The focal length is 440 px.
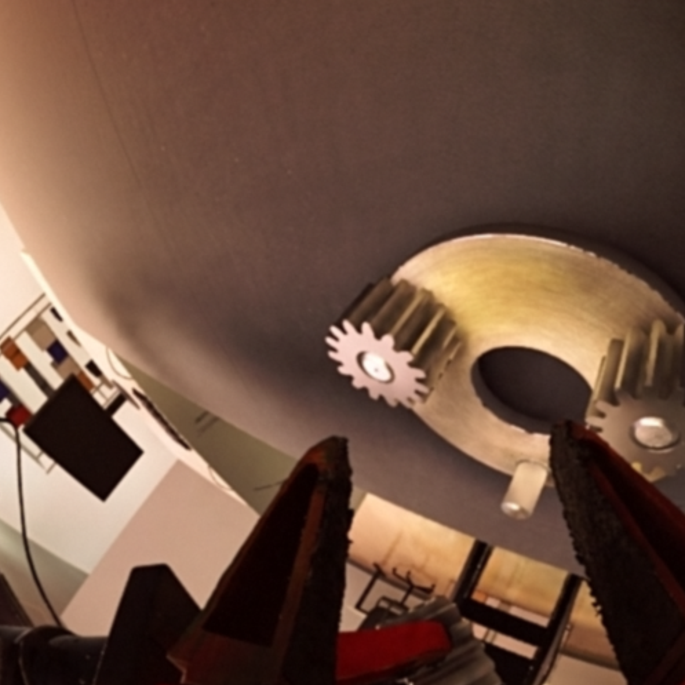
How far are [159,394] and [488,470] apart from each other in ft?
3.758

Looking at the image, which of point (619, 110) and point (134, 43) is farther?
point (134, 43)

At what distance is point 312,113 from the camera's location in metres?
0.133

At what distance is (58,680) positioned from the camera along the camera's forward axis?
10.3cm

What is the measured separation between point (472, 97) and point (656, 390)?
8.9 centimetres

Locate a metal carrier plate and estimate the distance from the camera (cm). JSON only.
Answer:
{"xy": [567, 310], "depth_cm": 11.9}

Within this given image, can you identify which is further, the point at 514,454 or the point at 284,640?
the point at 514,454

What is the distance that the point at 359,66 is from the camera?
11.2cm

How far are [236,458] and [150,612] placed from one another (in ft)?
4.890

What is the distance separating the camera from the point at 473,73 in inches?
3.73

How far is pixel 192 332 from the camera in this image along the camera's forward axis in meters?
0.342

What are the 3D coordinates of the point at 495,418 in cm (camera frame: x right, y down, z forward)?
(6.4, 3.2, 17.6)

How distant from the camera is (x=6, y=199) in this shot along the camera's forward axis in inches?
19.72

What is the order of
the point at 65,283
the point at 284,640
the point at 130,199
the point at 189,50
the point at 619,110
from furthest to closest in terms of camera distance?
the point at 65,283, the point at 130,199, the point at 189,50, the point at 619,110, the point at 284,640

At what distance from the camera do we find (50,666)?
0.354 ft

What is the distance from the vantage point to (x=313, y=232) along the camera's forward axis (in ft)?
0.573

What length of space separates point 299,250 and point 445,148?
8.8cm

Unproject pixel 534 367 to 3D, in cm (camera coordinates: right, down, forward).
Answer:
(7.1, 0.9, 15.4)

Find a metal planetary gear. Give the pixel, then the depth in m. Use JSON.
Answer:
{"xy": [618, 397], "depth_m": 0.096}
